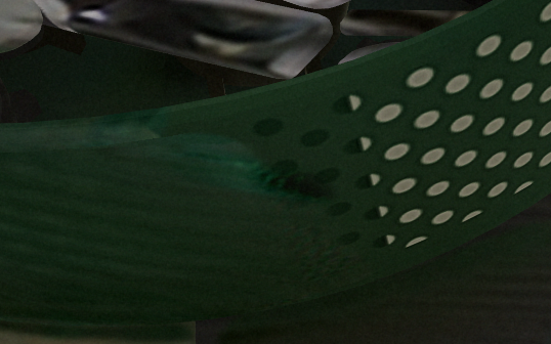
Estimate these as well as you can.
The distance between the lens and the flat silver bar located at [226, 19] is 17.3 cm.
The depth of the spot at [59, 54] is 19.0 cm.
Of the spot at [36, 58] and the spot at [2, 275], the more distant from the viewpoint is the spot at [36, 58].
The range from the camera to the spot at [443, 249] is 16.6 cm.
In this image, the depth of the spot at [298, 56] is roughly 16.9 cm.
